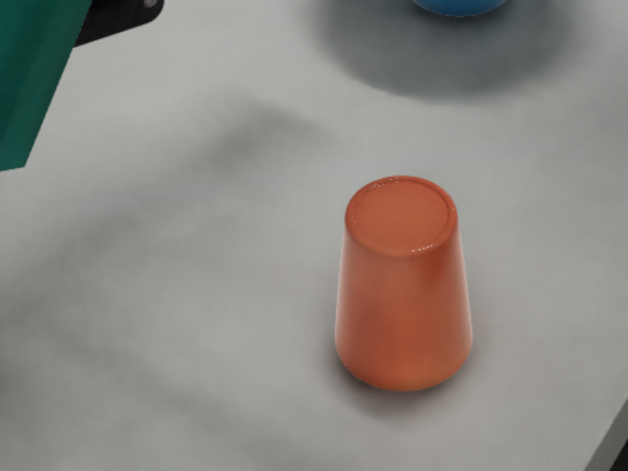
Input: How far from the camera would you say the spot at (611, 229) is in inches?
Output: 19.7 inches
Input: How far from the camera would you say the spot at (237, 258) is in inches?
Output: 19.7 inches
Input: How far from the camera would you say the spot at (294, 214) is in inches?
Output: 20.2 inches
